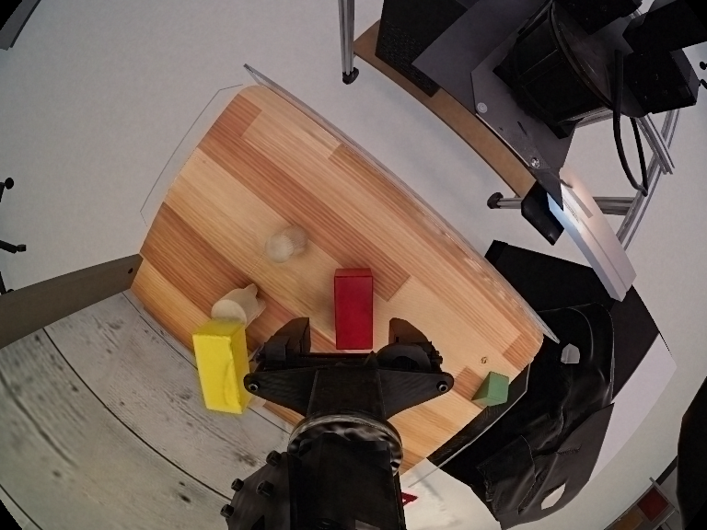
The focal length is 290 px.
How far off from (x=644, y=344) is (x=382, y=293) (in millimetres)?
529

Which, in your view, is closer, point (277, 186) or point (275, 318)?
point (277, 186)

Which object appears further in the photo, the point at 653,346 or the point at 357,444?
the point at 653,346

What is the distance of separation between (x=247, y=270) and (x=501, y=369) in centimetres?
26.8

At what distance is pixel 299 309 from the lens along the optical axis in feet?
0.82

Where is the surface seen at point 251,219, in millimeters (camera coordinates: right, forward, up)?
(-86, 234, 38)

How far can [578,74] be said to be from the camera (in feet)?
0.38

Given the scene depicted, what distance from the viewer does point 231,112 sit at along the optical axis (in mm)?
216

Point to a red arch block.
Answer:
(355,311)

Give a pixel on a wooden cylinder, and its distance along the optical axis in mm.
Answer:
[242, 304], 195 mm

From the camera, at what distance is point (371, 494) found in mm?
63

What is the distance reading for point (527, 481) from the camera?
0.29 metres

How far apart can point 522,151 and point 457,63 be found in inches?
3.65

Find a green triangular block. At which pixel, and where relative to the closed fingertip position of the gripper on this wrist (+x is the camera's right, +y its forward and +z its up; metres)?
(495, 391), offset (0.147, 0.062, -0.084)

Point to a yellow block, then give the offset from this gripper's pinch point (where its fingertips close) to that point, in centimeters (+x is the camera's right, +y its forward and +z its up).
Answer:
[231,363], offset (-7.5, -2.3, -1.9)

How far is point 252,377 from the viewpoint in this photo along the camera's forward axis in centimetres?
12.6

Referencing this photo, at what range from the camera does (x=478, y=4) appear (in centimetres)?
18.0

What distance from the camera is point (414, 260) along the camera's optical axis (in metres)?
0.24

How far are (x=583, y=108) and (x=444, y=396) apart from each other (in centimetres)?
28.6

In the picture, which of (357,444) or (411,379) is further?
(411,379)

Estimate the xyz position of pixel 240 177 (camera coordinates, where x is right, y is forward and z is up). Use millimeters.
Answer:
(-95, 227, 74)
